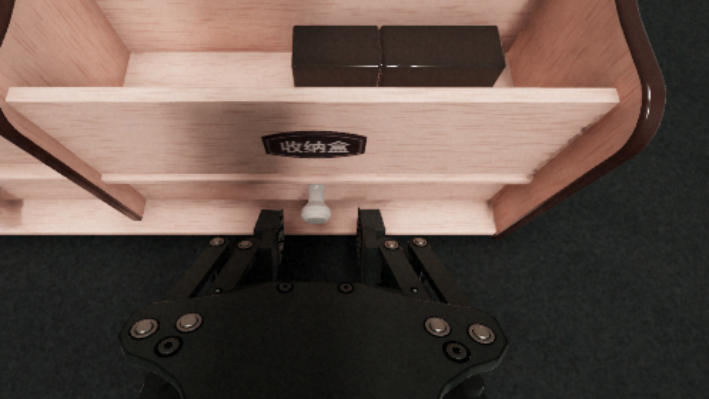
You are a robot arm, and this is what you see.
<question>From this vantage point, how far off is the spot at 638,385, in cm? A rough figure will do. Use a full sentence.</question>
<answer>The distance from the camera to the spot at 638,385 is 17 cm.</answer>
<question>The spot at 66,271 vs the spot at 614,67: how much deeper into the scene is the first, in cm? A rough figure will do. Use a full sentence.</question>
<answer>From the viewpoint, the spot at 66,271 is farther than the spot at 614,67 by approximately 6 cm.</answer>
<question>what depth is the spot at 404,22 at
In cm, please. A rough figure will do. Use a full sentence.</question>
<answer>The image puts the spot at 404,22 at a depth of 15 cm.</answer>
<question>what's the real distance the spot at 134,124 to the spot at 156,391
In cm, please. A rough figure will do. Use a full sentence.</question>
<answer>In the real scene, the spot at 134,124 and the spot at 156,391 are separated by 7 cm, point to point.</answer>
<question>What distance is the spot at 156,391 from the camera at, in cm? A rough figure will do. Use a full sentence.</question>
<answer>The spot at 156,391 appears at a camera distance of 9 cm.</answer>
